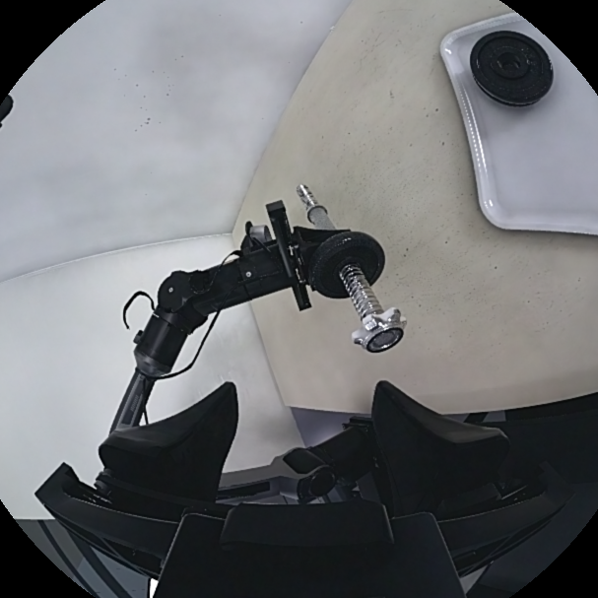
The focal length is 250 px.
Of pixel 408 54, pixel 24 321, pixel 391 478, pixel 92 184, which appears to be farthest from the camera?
pixel 24 321

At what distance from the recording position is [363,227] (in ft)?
1.253

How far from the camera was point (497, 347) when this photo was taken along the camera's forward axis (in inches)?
8.84

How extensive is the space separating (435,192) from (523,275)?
0.479 feet

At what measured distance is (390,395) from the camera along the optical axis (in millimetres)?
93

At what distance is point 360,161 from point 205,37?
380mm

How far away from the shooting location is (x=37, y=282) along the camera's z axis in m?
0.556

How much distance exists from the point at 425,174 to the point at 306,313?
40.4cm

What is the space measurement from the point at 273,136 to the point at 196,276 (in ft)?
1.638

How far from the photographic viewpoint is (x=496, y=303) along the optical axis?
0.221m

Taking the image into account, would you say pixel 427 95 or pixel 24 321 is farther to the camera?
pixel 24 321

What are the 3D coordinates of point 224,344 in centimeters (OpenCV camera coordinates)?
(-26.1, 15.7, 82.9)

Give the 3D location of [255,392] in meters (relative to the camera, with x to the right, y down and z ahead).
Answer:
(-0.153, 0.327, 0.820)

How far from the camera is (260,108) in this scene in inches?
18.23

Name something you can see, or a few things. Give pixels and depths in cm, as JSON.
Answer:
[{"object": "black plate", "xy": [320, 264], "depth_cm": 26.3}, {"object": "silver dumbbell bar", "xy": [369, 300], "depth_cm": 23.1}, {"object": "silver star nut", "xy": [360, 337], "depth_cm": 21.3}]

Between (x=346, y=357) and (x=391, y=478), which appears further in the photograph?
(x=346, y=357)

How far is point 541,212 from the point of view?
5.92 inches

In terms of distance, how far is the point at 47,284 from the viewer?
57.8 cm
